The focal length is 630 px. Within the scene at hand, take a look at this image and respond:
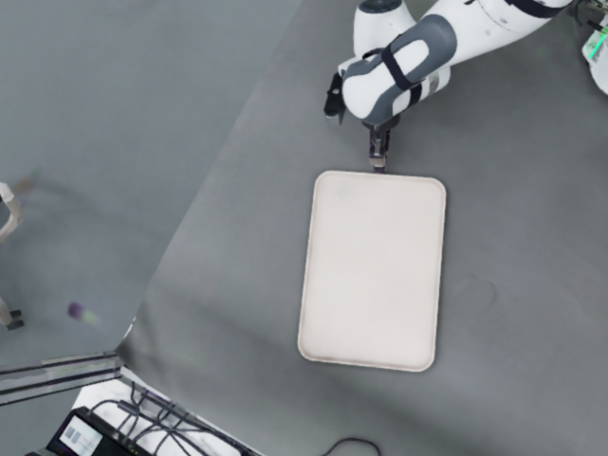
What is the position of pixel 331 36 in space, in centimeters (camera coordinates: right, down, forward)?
(6.0, -41.0, 132.9)

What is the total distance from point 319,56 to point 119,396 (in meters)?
0.813

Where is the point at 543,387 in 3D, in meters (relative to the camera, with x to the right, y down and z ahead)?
(0.449, 0.298, 1.160)

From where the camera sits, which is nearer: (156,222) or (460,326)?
(460,326)

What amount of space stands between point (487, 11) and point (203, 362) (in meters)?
0.880

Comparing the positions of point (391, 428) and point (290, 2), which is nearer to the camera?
point (391, 428)

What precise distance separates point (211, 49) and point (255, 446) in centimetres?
140.9

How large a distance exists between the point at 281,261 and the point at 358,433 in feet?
1.196

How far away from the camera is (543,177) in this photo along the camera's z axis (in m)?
1.210

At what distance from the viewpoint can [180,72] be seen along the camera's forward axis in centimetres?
218.2

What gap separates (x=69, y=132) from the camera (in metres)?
2.223

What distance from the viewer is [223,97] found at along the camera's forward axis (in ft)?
7.035

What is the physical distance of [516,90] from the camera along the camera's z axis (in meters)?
1.242

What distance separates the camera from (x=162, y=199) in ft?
7.001

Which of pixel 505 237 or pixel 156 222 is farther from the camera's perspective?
pixel 156 222

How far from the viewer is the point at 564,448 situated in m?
1.141

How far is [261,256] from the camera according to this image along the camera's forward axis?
1294 mm
